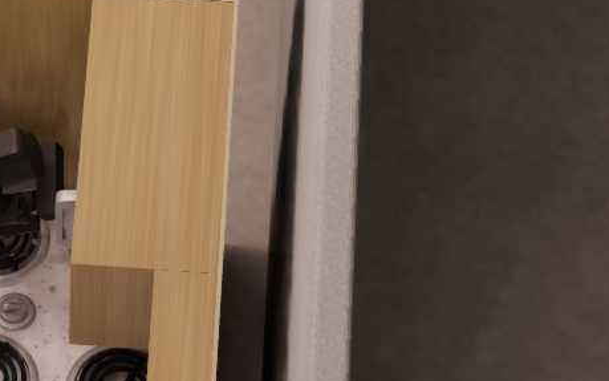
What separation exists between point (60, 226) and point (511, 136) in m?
1.380

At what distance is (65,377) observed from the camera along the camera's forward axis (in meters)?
4.425

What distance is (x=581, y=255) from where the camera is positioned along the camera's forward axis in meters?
5.271

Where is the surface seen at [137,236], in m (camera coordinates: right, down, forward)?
(-0.185, 0.051, 4.013)

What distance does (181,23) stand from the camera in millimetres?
4165

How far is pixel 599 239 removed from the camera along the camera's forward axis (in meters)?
5.287

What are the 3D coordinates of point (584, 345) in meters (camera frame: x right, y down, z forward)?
(0.401, 0.223, 5.193)

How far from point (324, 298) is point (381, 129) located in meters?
1.904

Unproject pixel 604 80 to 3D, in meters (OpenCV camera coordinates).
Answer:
(0.449, -0.165, 5.433)

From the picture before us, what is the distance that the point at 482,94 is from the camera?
17.732 ft

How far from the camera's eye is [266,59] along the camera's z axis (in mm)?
5413

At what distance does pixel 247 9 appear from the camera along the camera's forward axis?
17.903 ft

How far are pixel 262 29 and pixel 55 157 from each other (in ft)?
3.779

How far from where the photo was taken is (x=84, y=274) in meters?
4.009

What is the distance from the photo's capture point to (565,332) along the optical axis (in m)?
5.202
